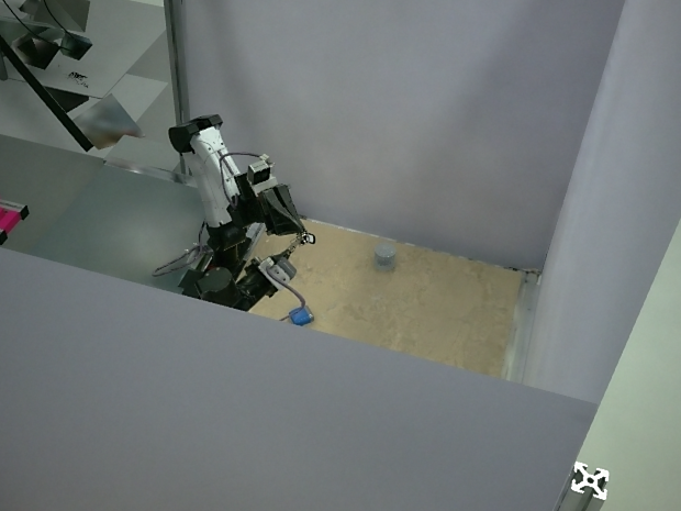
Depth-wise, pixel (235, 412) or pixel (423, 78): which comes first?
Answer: Pixel (235, 412)
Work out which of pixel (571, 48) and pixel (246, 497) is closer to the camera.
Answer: Pixel (246, 497)
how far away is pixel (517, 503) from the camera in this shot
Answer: 0.93 metres
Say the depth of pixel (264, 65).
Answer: 2.13 metres
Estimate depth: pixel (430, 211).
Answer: 2.27 metres
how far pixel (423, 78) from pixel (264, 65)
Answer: 0.41 metres
